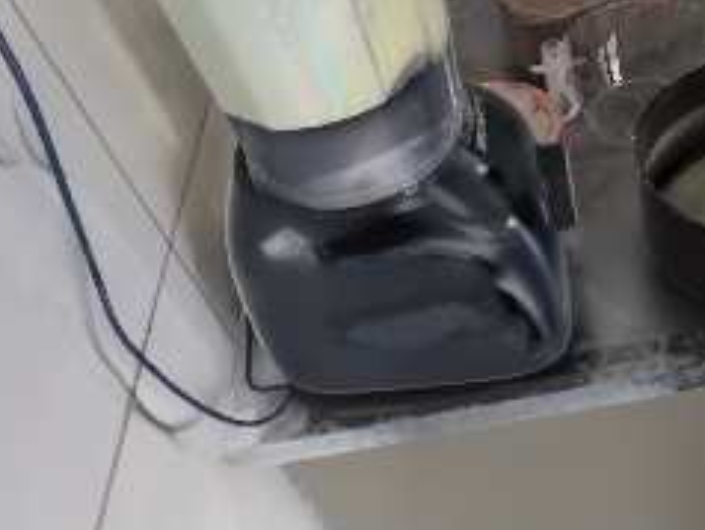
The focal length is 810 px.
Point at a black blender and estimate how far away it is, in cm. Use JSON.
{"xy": [445, 273], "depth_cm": 44.4}
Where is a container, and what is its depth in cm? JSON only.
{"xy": [516, 28], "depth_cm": 68.9}
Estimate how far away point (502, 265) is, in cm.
44.5
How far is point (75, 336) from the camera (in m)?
0.403
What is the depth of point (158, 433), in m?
0.465
